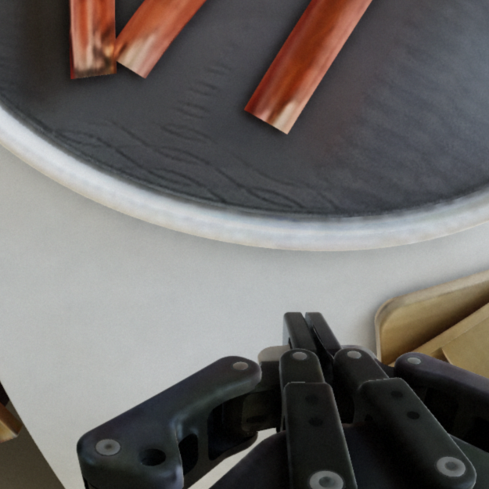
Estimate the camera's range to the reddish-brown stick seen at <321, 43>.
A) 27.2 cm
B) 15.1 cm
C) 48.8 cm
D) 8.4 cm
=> B)
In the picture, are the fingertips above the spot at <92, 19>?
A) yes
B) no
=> B)
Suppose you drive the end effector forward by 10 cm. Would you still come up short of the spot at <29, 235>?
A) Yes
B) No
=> B)
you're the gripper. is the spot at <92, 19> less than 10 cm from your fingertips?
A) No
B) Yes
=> A)
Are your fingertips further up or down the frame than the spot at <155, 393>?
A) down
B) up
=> B)
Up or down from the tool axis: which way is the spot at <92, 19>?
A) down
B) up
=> B)
